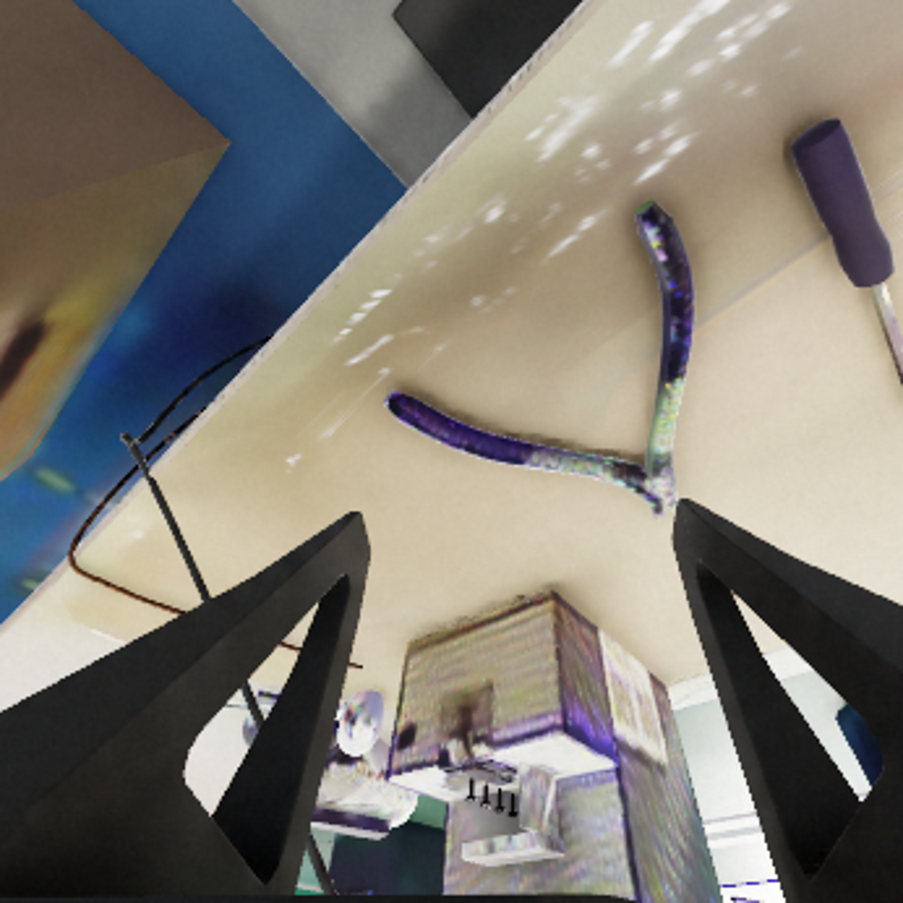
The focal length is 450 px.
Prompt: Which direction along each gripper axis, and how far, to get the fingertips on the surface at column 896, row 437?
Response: Measured from the fingertips in the tool frame, the surface at column 896, row 437 lies 17 centimeters right, 3 centimeters down and 9 centimeters forward.

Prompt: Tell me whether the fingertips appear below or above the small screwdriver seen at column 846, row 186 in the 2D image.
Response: In the 2D image, the fingertips are below the small screwdriver seen at column 846, row 186.

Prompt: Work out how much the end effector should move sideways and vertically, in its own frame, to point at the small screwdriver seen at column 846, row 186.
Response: Move the gripper 9 centimeters right and 7 centimeters up.

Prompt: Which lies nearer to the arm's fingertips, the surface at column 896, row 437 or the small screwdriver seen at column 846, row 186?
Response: The small screwdriver seen at column 846, row 186 is nearest.

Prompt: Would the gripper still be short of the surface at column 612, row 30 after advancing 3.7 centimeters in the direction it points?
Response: yep

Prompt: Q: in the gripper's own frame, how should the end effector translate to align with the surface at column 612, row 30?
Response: 2 centimeters right and 11 centimeters up.

